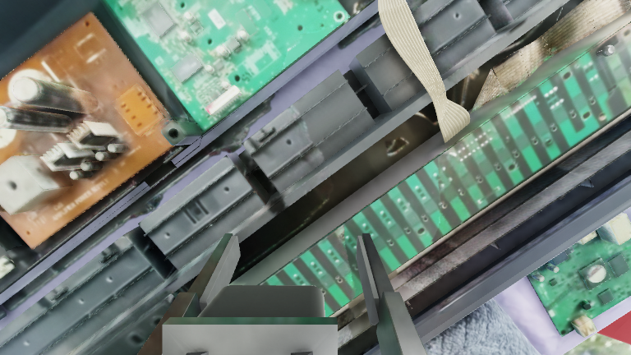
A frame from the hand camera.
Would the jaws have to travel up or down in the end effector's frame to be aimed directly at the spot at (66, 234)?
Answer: down
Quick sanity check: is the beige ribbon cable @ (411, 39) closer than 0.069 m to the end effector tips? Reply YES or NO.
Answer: NO
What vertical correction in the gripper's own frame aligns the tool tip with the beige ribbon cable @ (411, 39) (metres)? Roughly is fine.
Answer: up: 0.11 m
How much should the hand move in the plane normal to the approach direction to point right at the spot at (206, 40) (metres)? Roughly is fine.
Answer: left: 0.07 m / up: 0.11 m
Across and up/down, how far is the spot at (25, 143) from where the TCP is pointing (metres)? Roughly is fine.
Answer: left: 0.22 m / up: 0.04 m
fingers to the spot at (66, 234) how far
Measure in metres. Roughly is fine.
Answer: 0.21 m
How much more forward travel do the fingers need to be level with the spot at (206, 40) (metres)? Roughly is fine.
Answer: 0.09 m
